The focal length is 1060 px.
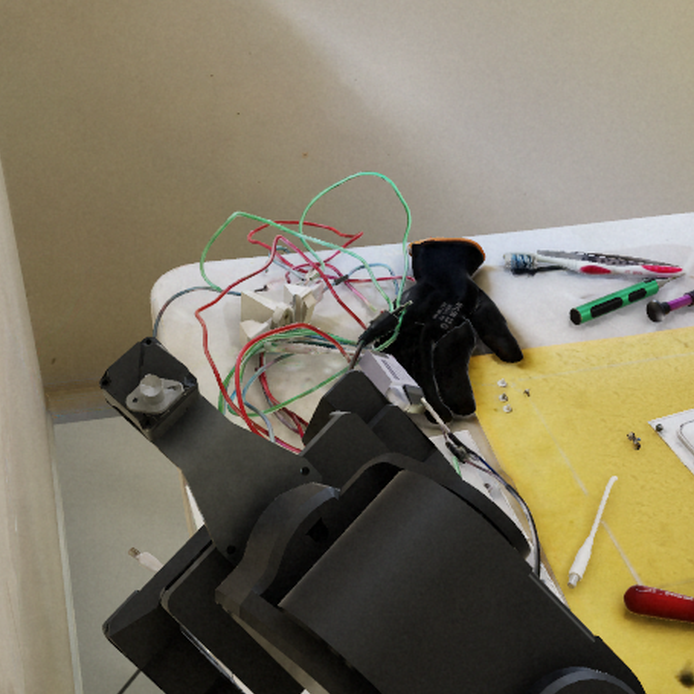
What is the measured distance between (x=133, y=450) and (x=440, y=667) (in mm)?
1539

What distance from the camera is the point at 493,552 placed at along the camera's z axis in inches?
12.08

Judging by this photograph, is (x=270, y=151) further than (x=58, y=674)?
Yes

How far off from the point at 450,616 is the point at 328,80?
4.369 ft

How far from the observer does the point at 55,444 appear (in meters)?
1.781

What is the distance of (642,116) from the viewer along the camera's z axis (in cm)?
172.1

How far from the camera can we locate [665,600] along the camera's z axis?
68.9 centimetres

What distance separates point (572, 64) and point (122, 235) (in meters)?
0.732

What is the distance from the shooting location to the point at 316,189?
1.660 meters

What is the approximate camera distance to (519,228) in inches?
71.00

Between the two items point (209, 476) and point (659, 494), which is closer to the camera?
point (209, 476)

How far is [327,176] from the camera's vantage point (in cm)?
164.9

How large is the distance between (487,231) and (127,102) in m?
0.632

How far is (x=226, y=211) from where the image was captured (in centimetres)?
164.5

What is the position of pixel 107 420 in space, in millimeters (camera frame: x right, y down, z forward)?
(-413, 127, 1837)

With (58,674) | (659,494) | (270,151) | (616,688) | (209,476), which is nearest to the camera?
(616,688)

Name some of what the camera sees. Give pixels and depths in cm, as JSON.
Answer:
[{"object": "red white toothbrush", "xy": [572, 264], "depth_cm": 99.6}, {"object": "black cable", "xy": [461, 446], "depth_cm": 79.8}]

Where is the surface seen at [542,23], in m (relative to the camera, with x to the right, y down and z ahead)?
(0.286, -0.473, 1.574)
